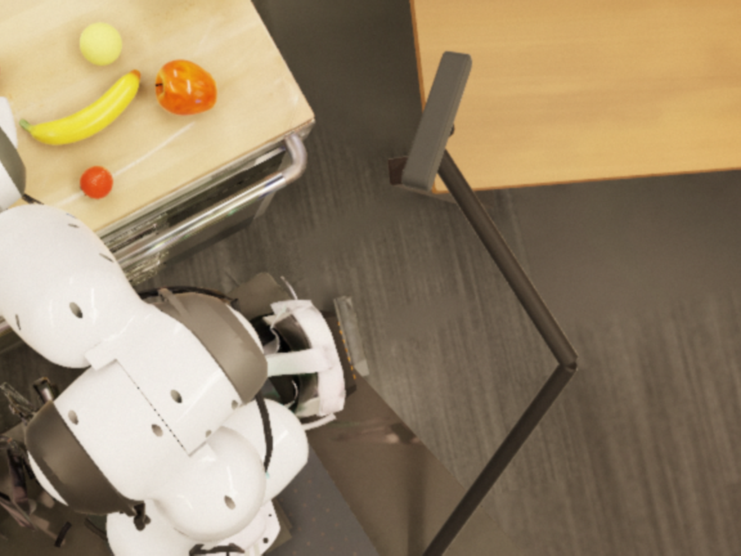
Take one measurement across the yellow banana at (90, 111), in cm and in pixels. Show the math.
True size ≈ 15.6 cm
Edges: (33, 137), (136, 92)
Size in pixels = √((136 − 33)² + (137 − 92)²) = 112 px
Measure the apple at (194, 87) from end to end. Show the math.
True size ≈ 8.7 cm
Edges: (155, 87), (217, 87)
Size in pixels = 217 − 155 = 62 px
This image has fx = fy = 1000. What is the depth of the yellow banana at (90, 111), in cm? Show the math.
Depth = focal length × true size ÷ size in pixels = 1000 × 15.6 ÷ 112 = 139.3 cm
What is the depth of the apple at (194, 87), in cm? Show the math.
Depth = focal length × true size ÷ size in pixels = 1000 × 8.7 ÷ 62 = 140.3 cm
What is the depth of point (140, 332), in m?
0.832
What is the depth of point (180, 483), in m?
0.860
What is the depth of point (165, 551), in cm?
107.7
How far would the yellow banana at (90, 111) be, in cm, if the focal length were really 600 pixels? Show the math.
Depth = focal length × true size ÷ size in pixels = 600 × 15.6 ÷ 112 = 83.6 cm
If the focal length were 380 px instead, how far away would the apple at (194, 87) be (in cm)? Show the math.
Depth = focal length × true size ÷ size in pixels = 380 × 8.7 ÷ 62 = 53.3 cm
